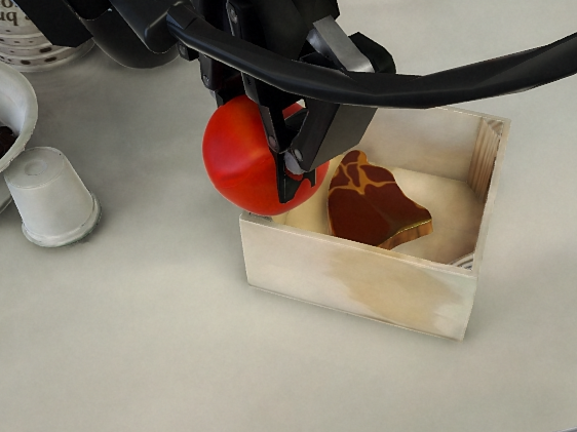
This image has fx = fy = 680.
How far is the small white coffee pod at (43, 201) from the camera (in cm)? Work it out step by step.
Real size ≈ 4.3 cm
Edge pixels: (22, 218), (77, 175)
Size in pixels = √((77 − 22)² + (218 − 175)²) = 70 px
Depth = focal length × real size / size in pixels = 680 × 4.3 / 70 = 41.8 cm
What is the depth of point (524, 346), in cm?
39.9
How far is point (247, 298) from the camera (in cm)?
41.5
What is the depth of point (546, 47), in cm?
10.7
